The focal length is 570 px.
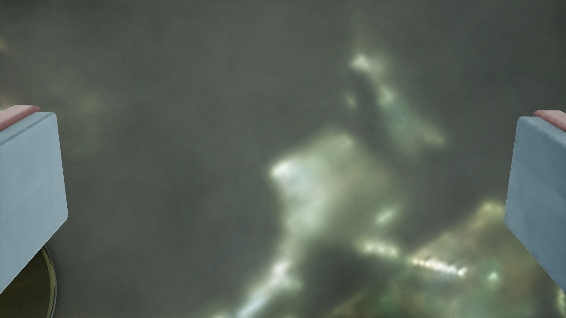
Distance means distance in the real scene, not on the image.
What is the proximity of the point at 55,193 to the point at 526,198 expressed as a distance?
0.252 ft

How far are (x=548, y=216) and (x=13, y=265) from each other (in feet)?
0.253

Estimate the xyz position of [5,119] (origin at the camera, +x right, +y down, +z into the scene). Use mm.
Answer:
(-42, -6, 86)

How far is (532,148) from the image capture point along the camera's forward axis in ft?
0.293

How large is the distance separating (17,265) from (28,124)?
21mm

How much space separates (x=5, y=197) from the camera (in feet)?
0.258

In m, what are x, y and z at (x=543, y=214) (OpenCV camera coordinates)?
(0.039, 0.008, 0.085)

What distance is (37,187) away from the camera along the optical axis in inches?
3.49

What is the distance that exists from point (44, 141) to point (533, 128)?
7.7 cm

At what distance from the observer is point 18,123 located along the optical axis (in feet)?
0.287

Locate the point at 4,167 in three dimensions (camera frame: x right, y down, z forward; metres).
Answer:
(-0.038, 0.001, 0.078)

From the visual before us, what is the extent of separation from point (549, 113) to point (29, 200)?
82mm

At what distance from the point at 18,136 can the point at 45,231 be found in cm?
1.8

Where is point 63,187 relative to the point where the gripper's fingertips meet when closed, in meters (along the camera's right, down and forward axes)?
(-0.039, 0.007, -0.011)

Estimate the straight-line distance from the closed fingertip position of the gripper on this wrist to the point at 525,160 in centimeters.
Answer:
4.2

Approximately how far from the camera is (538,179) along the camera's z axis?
0.087m

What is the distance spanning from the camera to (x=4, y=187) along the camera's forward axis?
78mm

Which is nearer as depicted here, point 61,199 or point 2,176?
point 2,176

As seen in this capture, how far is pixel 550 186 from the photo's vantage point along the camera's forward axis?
0.273ft

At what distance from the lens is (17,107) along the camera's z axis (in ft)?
0.307

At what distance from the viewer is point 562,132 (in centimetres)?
8.5

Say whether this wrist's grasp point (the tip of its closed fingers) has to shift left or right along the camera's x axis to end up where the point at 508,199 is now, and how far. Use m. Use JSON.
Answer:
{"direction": "right", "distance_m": 0.038}
